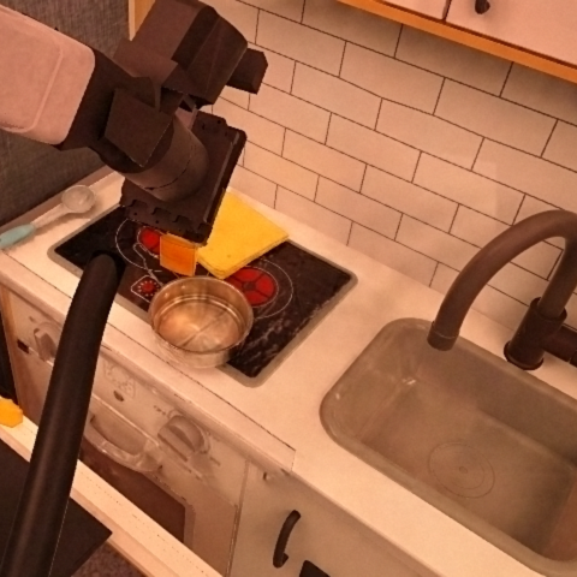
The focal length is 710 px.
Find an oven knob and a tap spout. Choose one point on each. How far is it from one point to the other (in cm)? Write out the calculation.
Oven knob: pixel (189, 445), depth ≈ 66.7 cm
Tap spout: pixel (539, 230), depth ≈ 53.1 cm
Offset in the image plane ≈ 32.5 cm
Depth offset = 66.7 - 53.1 = 13.6 cm
Straight-line distance = √(offset in the image plane² + depth offset²) = √(32.5² + 13.6²) = 35.2 cm
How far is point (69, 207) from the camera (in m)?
0.807
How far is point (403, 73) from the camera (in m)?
0.641
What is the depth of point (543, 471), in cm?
67.3
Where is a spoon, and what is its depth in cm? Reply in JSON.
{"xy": [83, 197], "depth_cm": 82.2}
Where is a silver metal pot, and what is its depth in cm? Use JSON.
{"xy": [202, 315], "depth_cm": 69.7}
